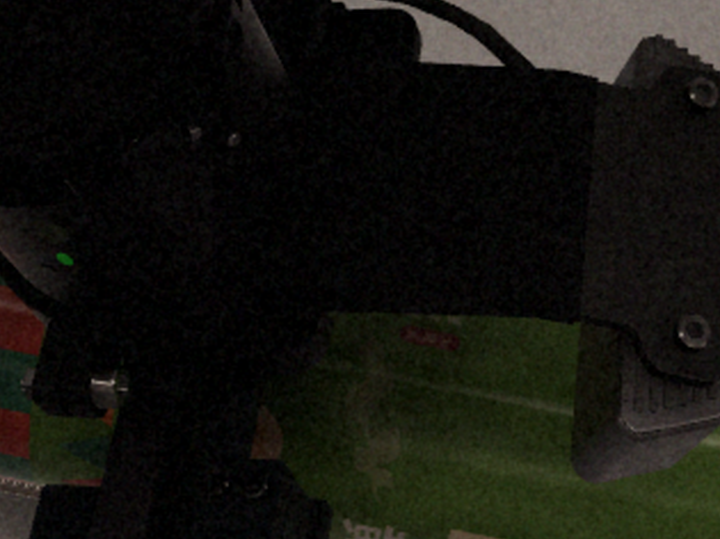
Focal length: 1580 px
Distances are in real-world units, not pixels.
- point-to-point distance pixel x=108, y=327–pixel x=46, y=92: 6 centimetres.
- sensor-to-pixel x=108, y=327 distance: 26 centimetres.
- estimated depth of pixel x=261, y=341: 27 centimetres.
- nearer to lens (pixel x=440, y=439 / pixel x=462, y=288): Pixel x=462, y=288.
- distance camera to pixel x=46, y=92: 21 centimetres.
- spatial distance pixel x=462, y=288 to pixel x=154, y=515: 7 centimetres.
